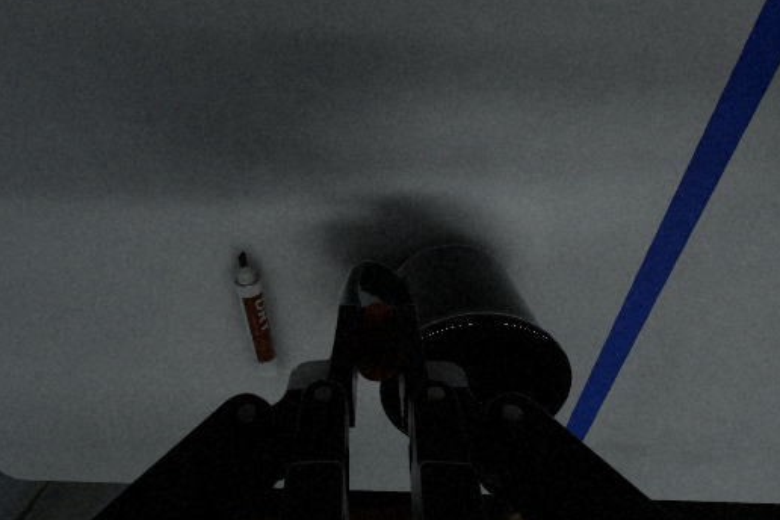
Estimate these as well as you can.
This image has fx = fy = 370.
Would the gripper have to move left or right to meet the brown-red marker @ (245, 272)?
left

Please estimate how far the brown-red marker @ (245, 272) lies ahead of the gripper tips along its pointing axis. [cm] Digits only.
10.7

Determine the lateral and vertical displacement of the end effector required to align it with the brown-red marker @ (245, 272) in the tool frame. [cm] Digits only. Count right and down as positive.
-9.1, 4.3

